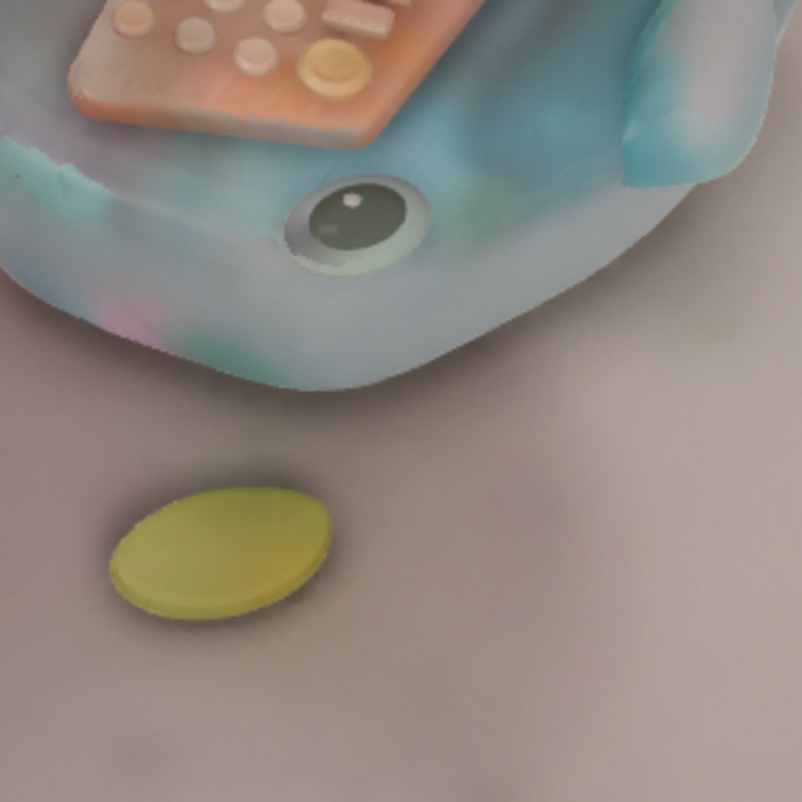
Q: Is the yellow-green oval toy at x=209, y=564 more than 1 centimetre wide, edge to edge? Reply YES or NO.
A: YES
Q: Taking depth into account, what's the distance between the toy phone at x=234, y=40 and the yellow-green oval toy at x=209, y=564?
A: 11.5 centimetres
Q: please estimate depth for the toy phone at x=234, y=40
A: 33.9 centimetres
